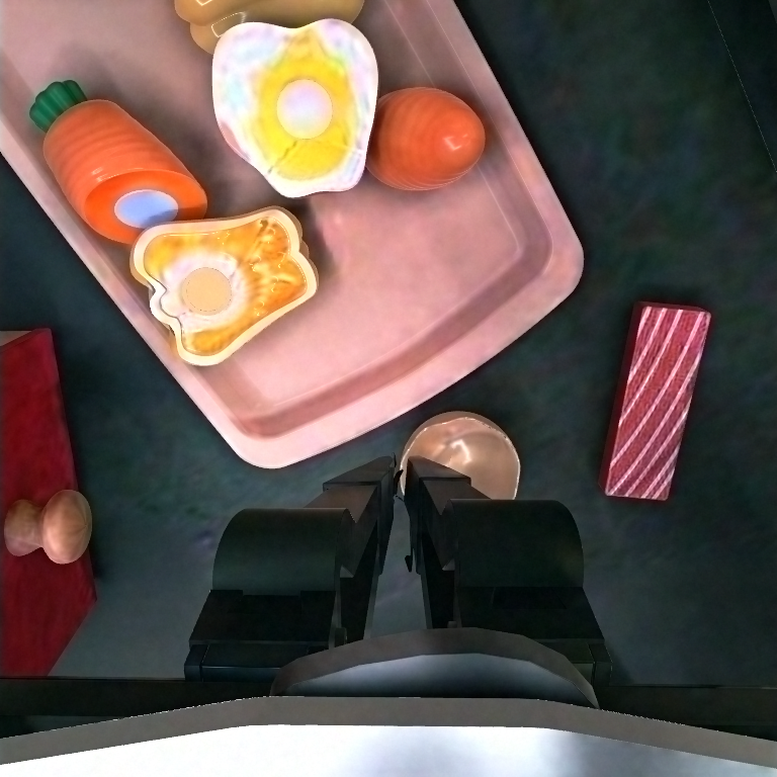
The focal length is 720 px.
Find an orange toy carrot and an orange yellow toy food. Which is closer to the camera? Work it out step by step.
Orange toy carrot: at (127, 166), depth ≈ 21.7 cm
Orange yellow toy food: at (208, 281), depth ≈ 23.9 cm
Comparison: 21.7 < 23.9
Closer: orange toy carrot
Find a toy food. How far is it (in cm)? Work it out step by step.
Location: (290, 130)
Opposite edges: (215, 113), (377, 105)
Apparent span = √((377 − 215)² + (113 − 105)²) = 162 px
Actual span ≈ 5.0 cm
Depth = focal length × actual span ÷ apparent span = 720 × 5.0 ÷ 162 = 22.2 cm
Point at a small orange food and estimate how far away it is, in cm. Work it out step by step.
Location: (423, 131)
Opposite edges: (418, 190), (438, 89)
Apparent span = √((438 − 418)² + (190 − 89)²) = 103 px
Actual span ≈ 3.1 cm
Depth = focal length × actual span ÷ apparent span = 720 × 3.1 ÷ 103 = 21.7 cm
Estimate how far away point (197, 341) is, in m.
0.243
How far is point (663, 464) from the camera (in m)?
0.274
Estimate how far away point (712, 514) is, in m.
0.293
